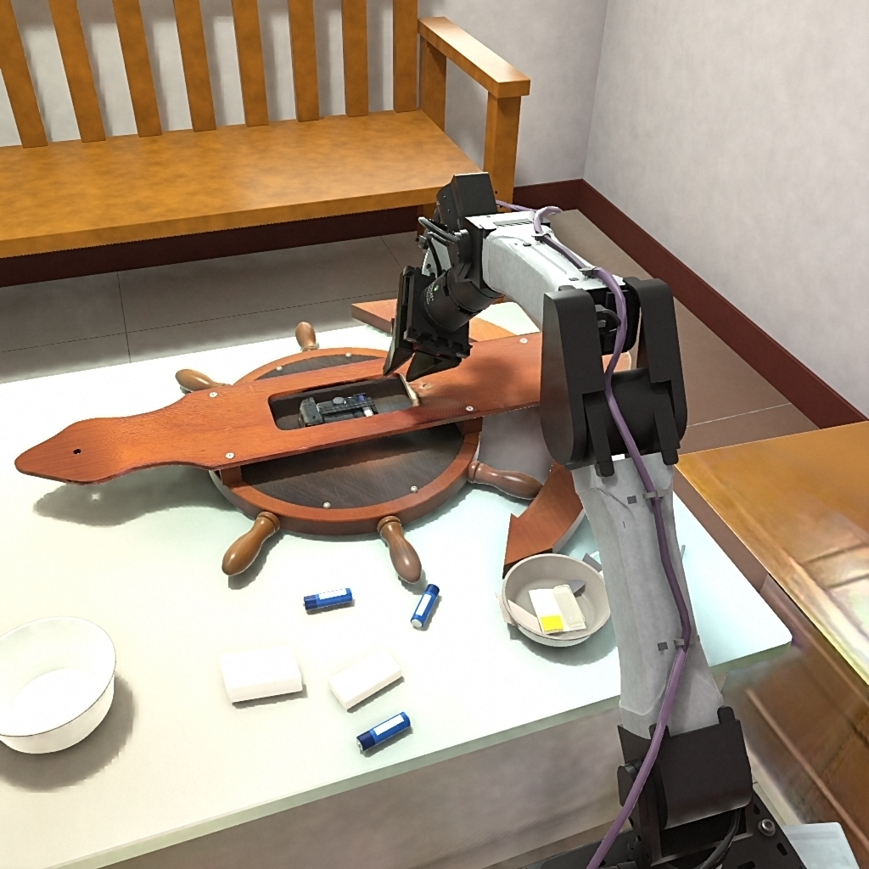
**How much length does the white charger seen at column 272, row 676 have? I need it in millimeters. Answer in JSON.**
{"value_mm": 67}

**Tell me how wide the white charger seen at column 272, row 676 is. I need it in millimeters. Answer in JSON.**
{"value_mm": 43}

